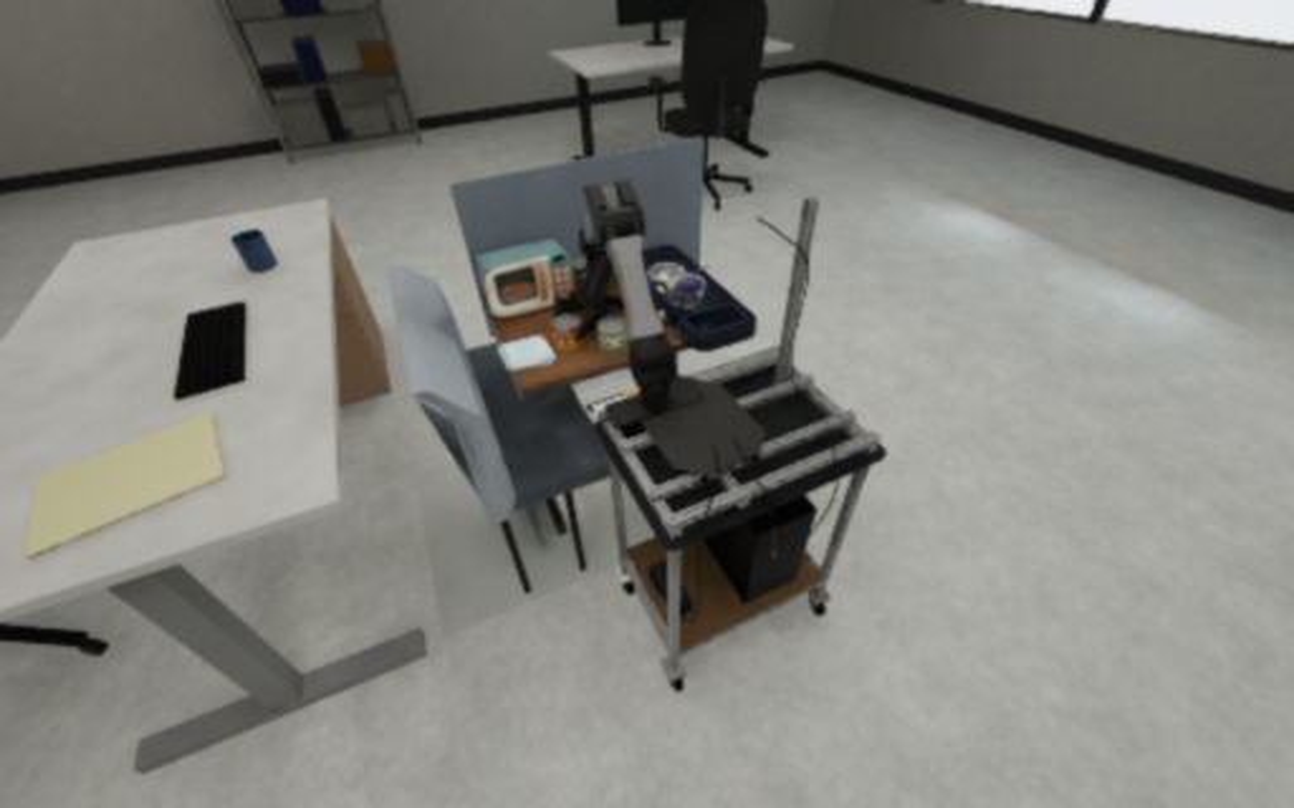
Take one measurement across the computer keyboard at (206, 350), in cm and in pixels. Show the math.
Physical size ≈ 14.1 cm
Edges: (181, 350), (245, 350)
Apparent size = 245 - 181 = 64 px
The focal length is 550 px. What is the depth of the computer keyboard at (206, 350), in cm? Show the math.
Distance from the camera = focal length · physical size / apparent size = 550 · 14.1 / 64 = 121.2 cm
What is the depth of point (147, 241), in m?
1.752
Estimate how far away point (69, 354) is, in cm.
130.0
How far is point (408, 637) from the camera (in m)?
1.471
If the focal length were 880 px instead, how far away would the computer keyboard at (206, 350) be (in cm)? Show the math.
Distance from the camera = focal length · physical size / apparent size = 880 · 14.1 / 64 = 193.9 cm
